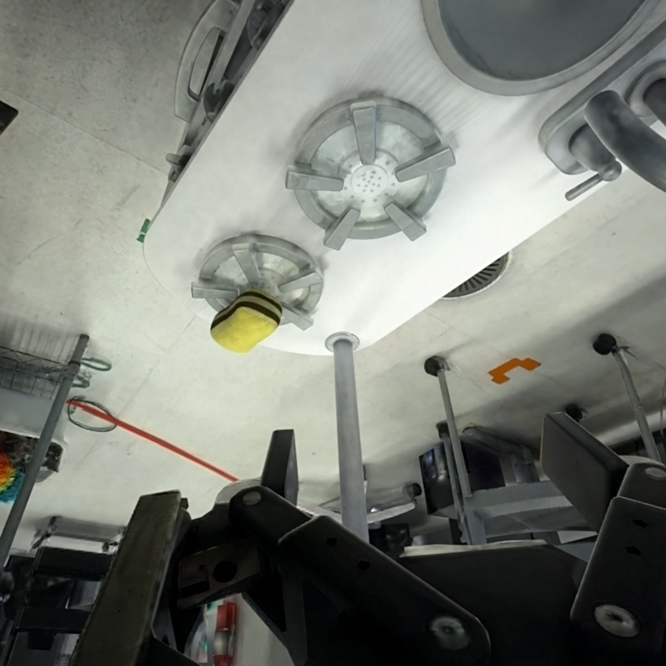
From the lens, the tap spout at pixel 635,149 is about 9 in away.
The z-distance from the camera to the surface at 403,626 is 3 in.
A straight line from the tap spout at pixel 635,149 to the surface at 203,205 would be 13 in long.
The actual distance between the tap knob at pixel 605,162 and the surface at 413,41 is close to 6 in.
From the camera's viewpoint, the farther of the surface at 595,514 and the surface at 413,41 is the surface at 413,41.
